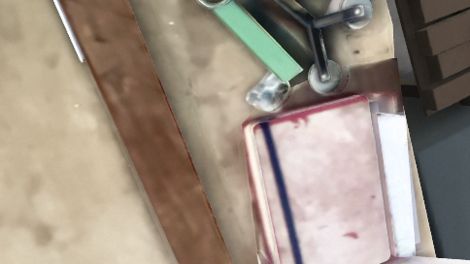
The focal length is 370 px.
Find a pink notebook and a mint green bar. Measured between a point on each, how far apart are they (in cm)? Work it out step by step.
Pink notebook: pixel (326, 181), depth ~ 41.6 cm
Mint green bar: pixel (250, 29), depth ~ 38.2 cm
Offset across the image ~ 18.4 cm
Depth offset = 41.6 - 38.2 = 3.4 cm
Straight-line distance = sqrt(offset across the image**2 + depth offset**2) = sqrt(18.4**2 + 3.4**2) = 18.7 cm
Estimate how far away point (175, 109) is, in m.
0.38
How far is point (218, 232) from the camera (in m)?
0.39
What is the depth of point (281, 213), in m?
0.41
